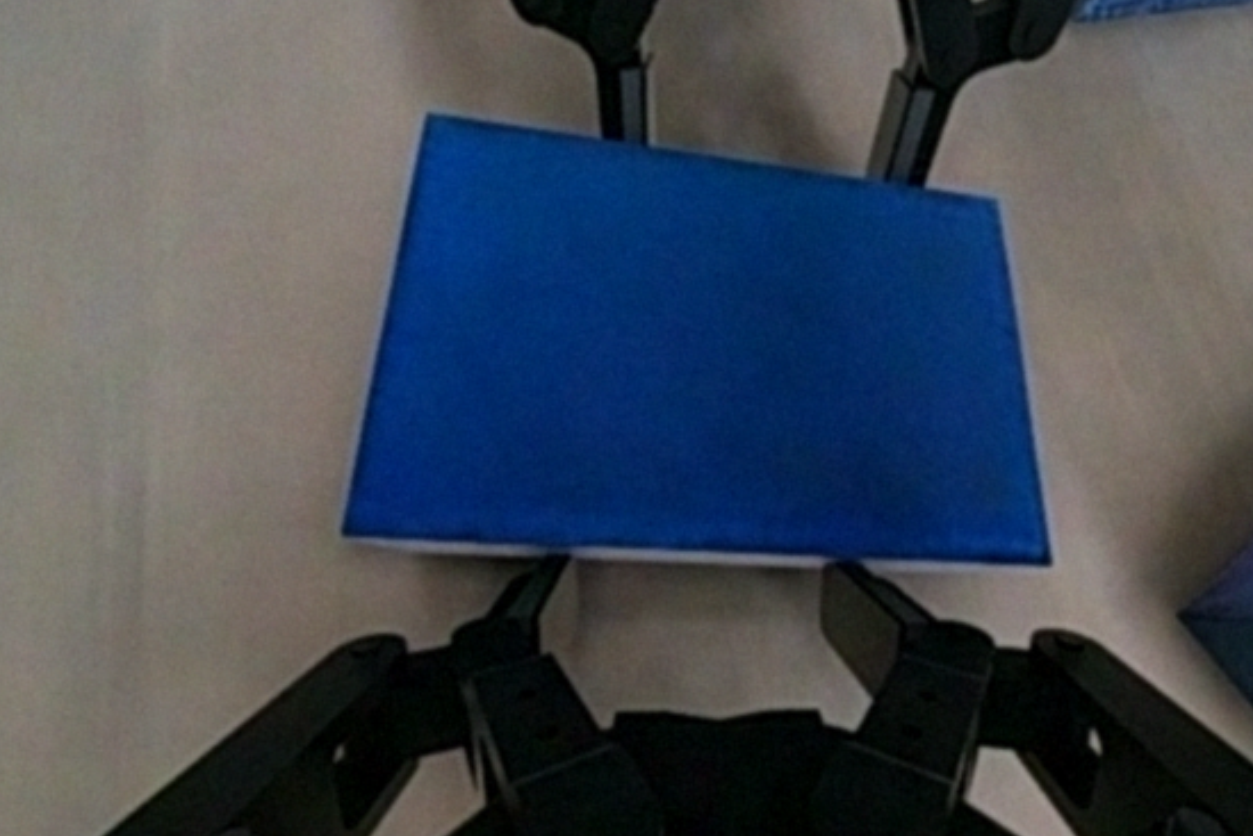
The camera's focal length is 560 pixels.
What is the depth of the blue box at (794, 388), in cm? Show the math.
True size ≈ 15.5 cm
Edge pixels: (383, 326), (1031, 424)
Size in the image = √((1031 − 383)² + (424 − 326)²) = 655 px
Depth = focal length × true size ÷ size in the image = 560 × 15.5 ÷ 655 = 13.3 cm
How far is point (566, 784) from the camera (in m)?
0.06
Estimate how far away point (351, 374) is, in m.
0.16
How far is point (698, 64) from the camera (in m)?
0.21
